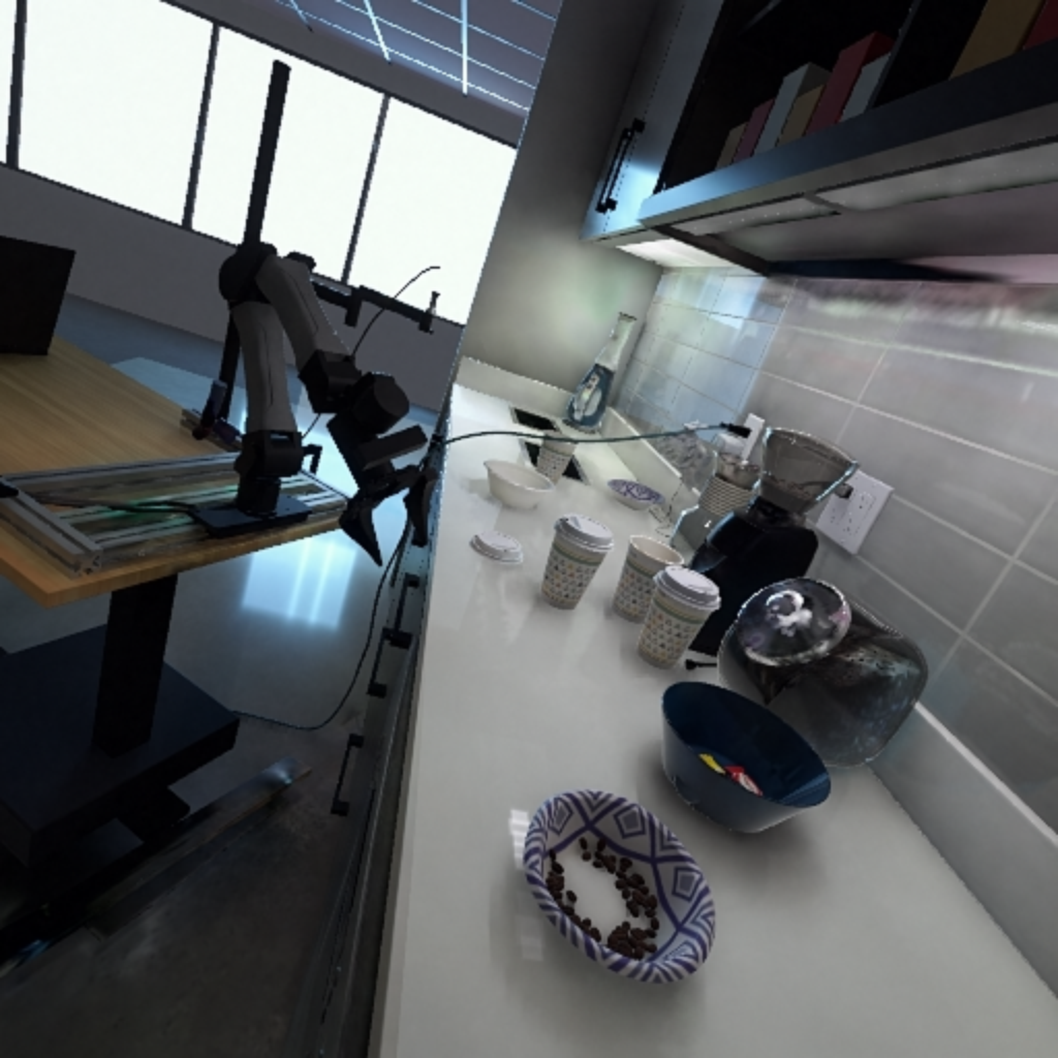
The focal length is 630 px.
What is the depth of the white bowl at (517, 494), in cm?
125.0
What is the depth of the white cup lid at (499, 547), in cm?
102.7
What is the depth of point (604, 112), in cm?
207.9
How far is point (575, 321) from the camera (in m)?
2.32
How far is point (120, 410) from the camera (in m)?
1.35
